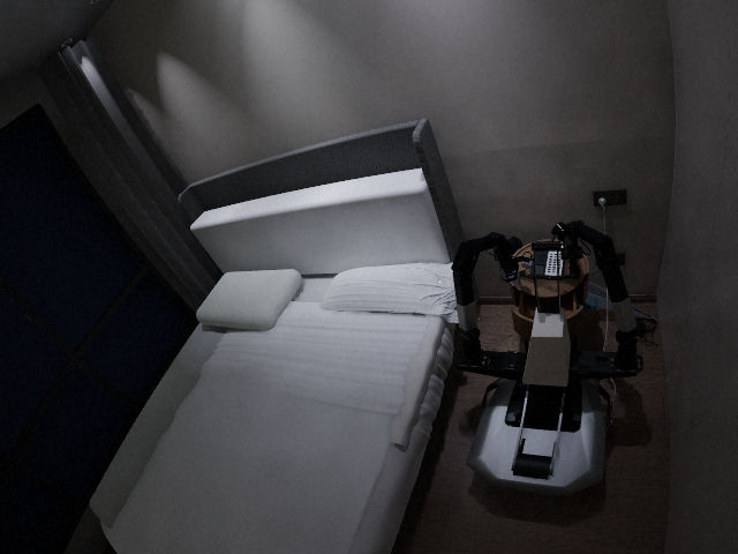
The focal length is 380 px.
- the spot at (519, 483) ↔ the wall socket located at (614, 193) distance: 4.5 feet.
- measured distance the spot at (565, 450) to the white bedding located at (406, 287): 3.5 feet.
- estimated 3D distance, the spot at (567, 252) to the spot at (411, 373): 2.7 feet.
- sensor-to-white bedding located at (406, 287) distance: 6.0 feet.
